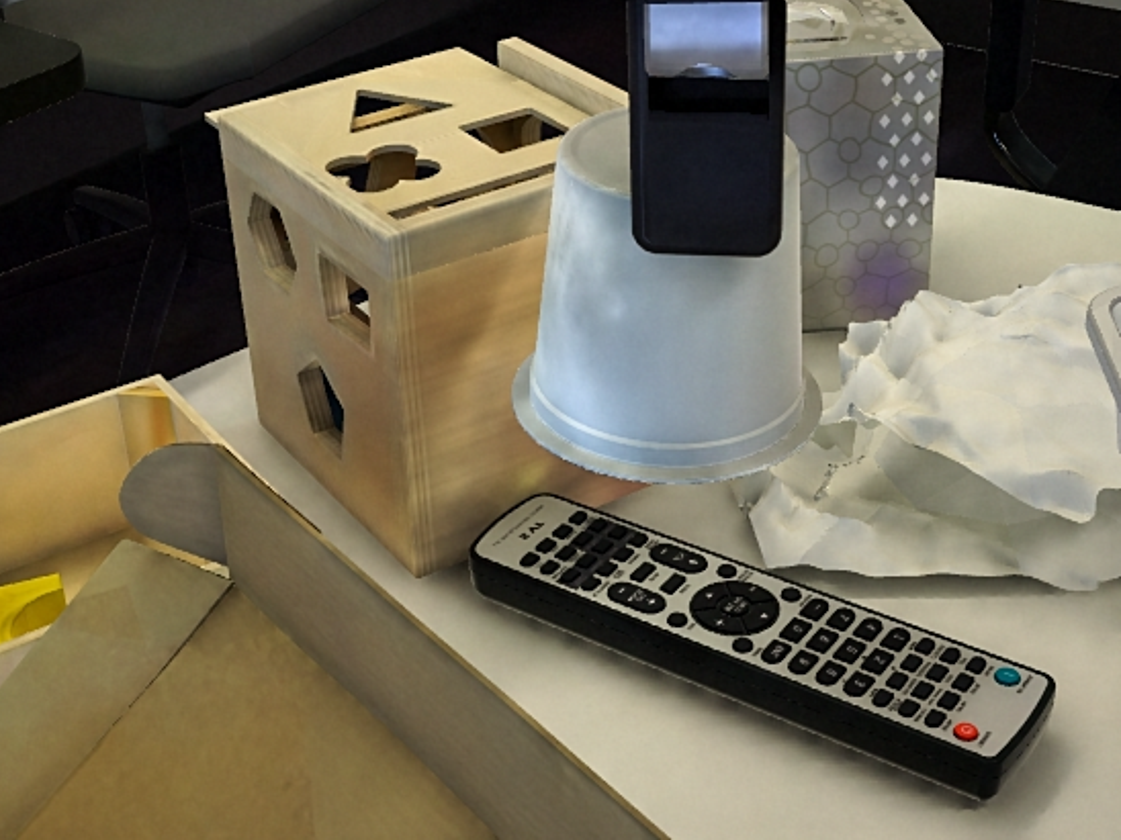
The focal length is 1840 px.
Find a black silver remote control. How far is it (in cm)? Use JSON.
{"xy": [702, 616], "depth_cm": 61.9}
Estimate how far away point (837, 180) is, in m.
0.796
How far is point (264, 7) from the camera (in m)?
2.090
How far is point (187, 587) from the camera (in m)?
0.507
